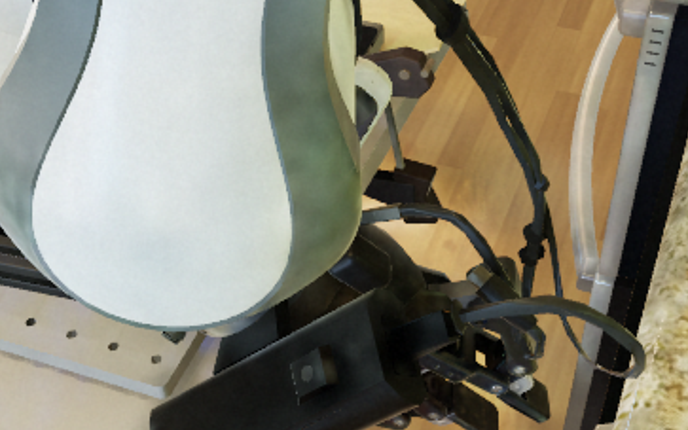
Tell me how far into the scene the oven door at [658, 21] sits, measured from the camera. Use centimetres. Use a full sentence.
From the viewpoint of this photo, the oven door at [658, 21] is 77.9 cm away.
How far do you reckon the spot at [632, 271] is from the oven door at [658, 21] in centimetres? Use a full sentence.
Between the spot at [632, 271] and the oven door at [658, 21], the distance is 27.3 cm.
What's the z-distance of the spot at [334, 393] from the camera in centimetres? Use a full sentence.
The distance between the lens and the spot at [334, 393] is 34.2 cm.
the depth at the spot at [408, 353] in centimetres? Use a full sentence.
Measured from the camera, the spot at [408, 353] is 33.6 cm away.
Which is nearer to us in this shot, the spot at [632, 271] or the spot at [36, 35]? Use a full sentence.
Comparing the spot at [632, 271] and the spot at [36, 35], the smaller distance from the camera belongs to the spot at [36, 35].
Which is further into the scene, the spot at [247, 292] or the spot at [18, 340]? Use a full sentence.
Between the spot at [247, 292] and the spot at [18, 340], the one lying at greater depth is the spot at [18, 340].
